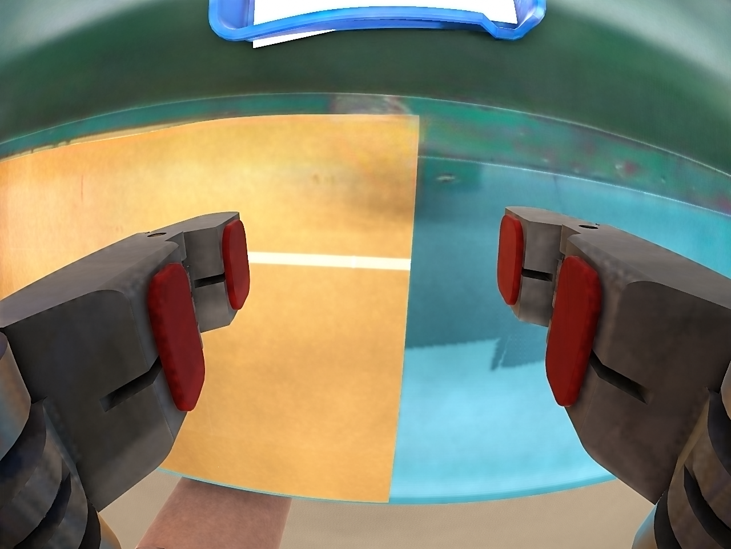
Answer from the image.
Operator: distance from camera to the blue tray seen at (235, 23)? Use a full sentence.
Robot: In camera coordinates, the blue tray seen at (235, 23) has a depth of 20.5 centimetres.
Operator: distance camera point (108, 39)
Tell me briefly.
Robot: Point (108, 39) is at a depth of 22.1 centimetres.
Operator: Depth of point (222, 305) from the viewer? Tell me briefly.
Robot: The image puts point (222, 305) at a depth of 11.3 centimetres.
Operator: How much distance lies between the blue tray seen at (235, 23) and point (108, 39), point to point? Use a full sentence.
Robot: From the blue tray seen at (235, 23) to point (108, 39) it is 15.0 centimetres.
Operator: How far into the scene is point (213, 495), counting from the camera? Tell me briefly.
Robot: The distance from the camera to point (213, 495) is 32.4 centimetres.
